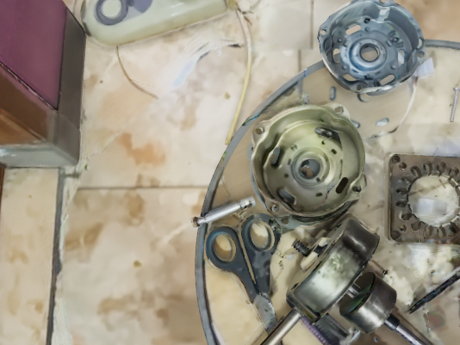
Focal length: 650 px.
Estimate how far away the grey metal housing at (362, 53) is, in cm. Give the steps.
Actual size ≈ 9.2 cm
Edge pixels: (335, 81), (406, 9)
Size in pixels = √((406 - 335)² + (81 - 9)²) = 101 px
Depth = focal length · actual size / size in pixels = 650 · 9.2 / 101 = 59.2 cm
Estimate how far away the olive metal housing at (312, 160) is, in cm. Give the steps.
Actual size ≈ 9.0 cm
Edge pixels: (251, 166), (365, 155)
Size in pixels = √((365 - 251)² + (166 - 155)²) = 115 px
Depth = focal length · actual size / size in pixels = 650 · 9.0 / 115 = 50.9 cm
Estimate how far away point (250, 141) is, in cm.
57.5
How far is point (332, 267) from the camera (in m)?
0.46
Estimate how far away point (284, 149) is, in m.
0.54
